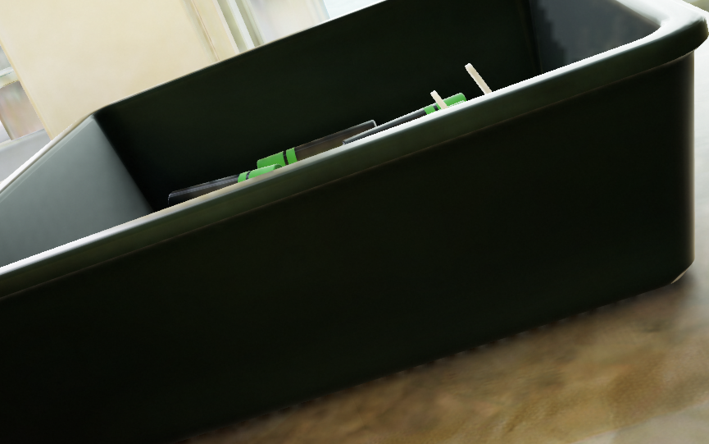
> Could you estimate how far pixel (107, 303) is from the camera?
172 millimeters
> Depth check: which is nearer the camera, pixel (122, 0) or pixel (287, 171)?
pixel (287, 171)
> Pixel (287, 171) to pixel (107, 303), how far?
44 millimeters
